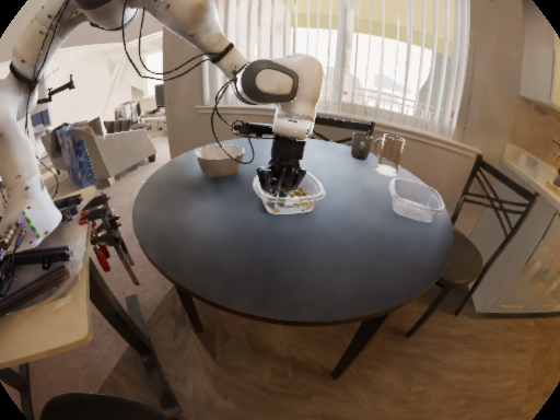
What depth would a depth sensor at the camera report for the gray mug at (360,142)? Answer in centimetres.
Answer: 88.2 centimeters.
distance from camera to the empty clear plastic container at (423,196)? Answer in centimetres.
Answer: 63.2 centimeters.
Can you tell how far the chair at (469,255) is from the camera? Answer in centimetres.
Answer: 81.7 centimeters.
